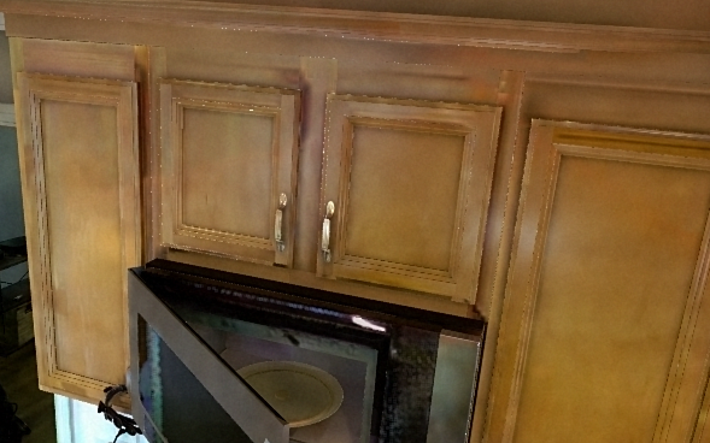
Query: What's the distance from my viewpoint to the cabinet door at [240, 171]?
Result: About 1286 millimetres.
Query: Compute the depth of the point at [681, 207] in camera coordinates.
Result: About 1056 millimetres.
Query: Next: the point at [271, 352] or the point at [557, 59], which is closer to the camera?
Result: The point at [557, 59].
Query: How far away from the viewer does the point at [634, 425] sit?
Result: About 1165 millimetres.
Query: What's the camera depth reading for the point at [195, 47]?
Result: About 1248 millimetres.
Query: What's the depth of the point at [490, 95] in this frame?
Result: About 1107 millimetres.
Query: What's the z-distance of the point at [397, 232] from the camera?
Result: About 1216 millimetres.
